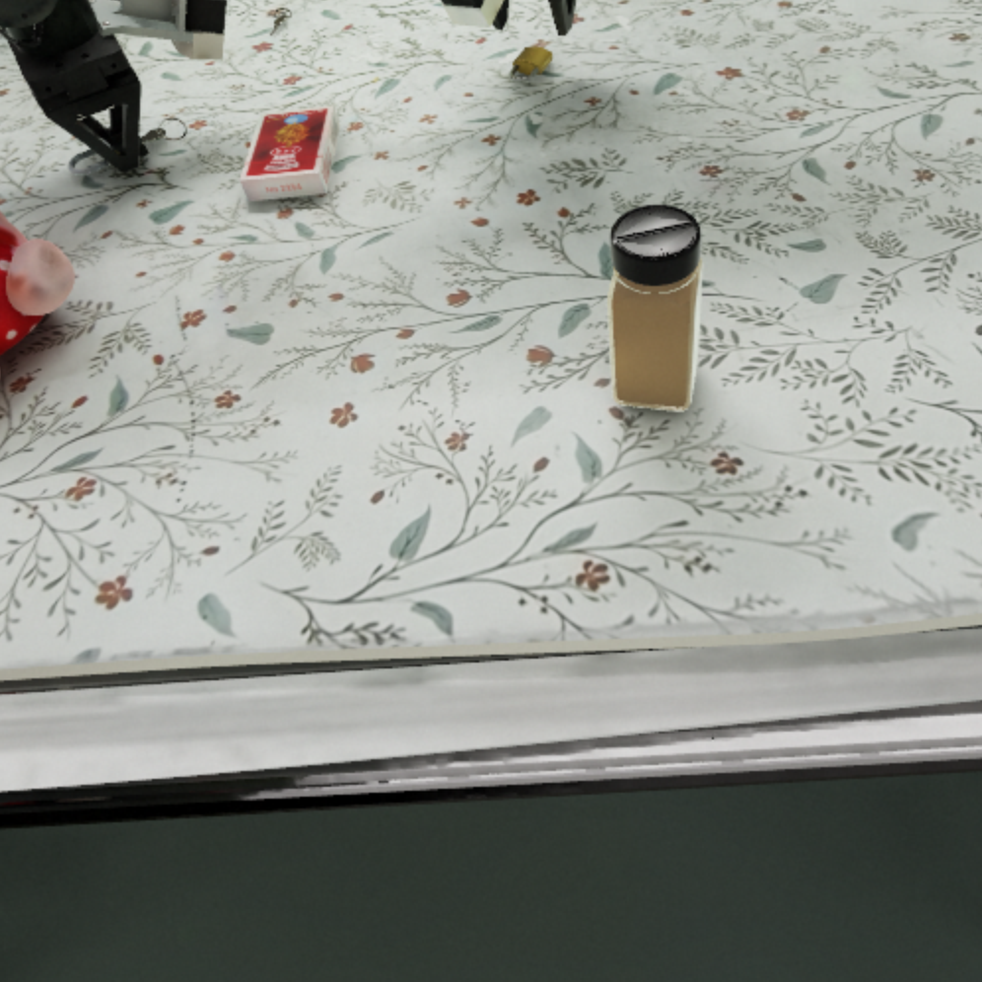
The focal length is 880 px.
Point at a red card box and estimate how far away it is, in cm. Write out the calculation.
Pixel: (294, 140)
Edges: (246, 158), (334, 149)
Apparent size = √((334 - 246)² + (158 - 149)²) = 88 px
Physical size ≈ 6.4 cm
Depth = focal length × physical size / apparent size = 880 × 6.4 / 88 = 64.0 cm
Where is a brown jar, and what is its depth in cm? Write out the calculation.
Pixel: (649, 367)
Edges: (609, 334), (700, 334)
Apparent size = 700 - 609 = 91 px
Physical size ≈ 4.5 cm
Depth = focal length × physical size / apparent size = 880 × 4.5 / 91 = 43.5 cm
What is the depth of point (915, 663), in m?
0.388
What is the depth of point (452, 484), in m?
0.461
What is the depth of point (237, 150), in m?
0.685
